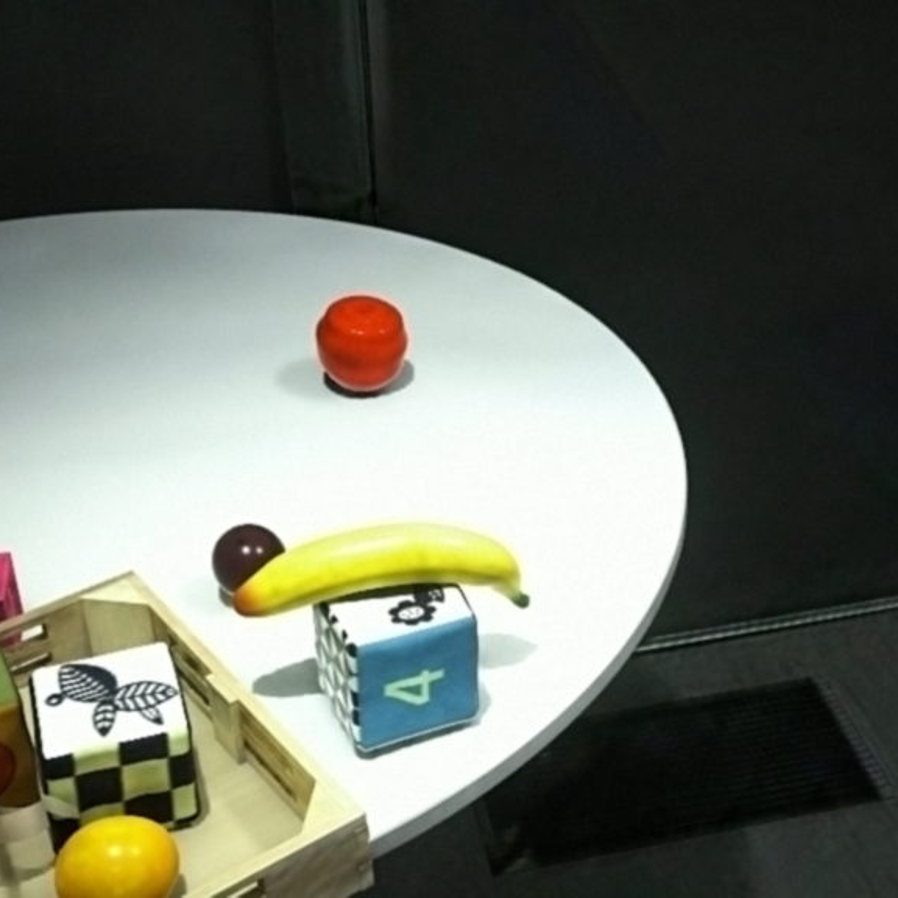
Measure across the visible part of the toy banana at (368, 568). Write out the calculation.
Real span ≈ 15.7 cm
Endpoints: (257, 572), (517, 564)
Apparent span = √((517 − 257)² + (572 − 564)²) = 260 px
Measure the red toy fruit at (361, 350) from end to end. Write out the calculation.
Real span ≈ 7.9 cm
Endpoints: (361, 296), (361, 391)
Apparent span = 391 − 296 = 95 px
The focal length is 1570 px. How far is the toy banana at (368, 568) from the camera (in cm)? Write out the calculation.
Distance from the camera = focal length × real span / apparent span = 1570 × 15.7 / 260 = 94.8 cm
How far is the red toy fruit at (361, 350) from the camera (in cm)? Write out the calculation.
Distance from the camera = focal length × real span / apparent span = 1570 × 7.9 / 95 = 130.6 cm
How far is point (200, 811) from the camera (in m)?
0.89
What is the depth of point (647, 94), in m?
1.75
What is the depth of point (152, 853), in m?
0.81
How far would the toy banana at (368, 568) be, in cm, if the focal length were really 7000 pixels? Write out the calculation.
Distance from the camera = focal length × real span / apparent span = 7000 × 15.7 / 260 = 422.7 cm
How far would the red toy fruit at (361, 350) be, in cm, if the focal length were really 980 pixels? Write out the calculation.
Distance from the camera = focal length × real span / apparent span = 980 × 7.9 / 95 = 81.5 cm
